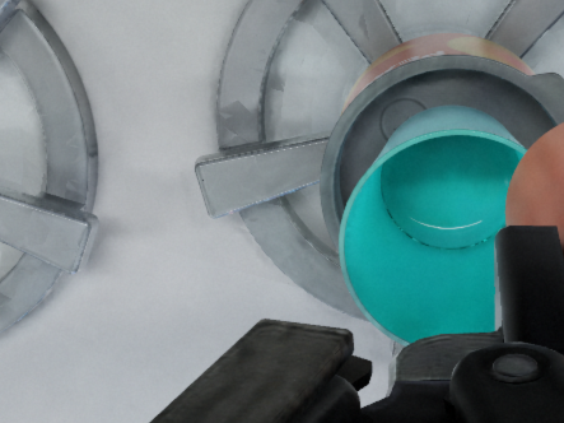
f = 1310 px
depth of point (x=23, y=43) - 39.5 centimeters
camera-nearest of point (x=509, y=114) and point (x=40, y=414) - point (x=509, y=114)
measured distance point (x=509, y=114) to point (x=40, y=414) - 19.4 centimeters
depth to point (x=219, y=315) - 42.0 centimeters
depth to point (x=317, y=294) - 40.4 centimeters
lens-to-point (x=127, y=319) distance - 42.3 centimeters
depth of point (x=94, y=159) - 40.8 centimeters
